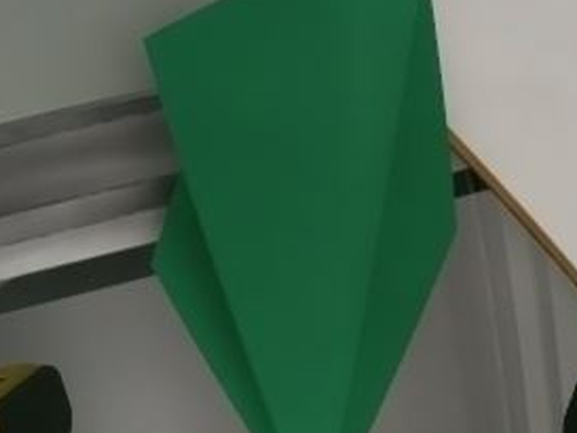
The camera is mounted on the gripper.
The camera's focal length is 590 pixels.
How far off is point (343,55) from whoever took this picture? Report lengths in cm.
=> 14.4
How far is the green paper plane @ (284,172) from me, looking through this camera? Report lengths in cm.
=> 15.5
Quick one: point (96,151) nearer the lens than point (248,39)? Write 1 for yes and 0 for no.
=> 0
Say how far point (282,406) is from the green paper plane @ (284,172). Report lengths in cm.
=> 7.4
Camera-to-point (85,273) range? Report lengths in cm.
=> 25.6
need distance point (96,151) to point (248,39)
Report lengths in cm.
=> 6.4
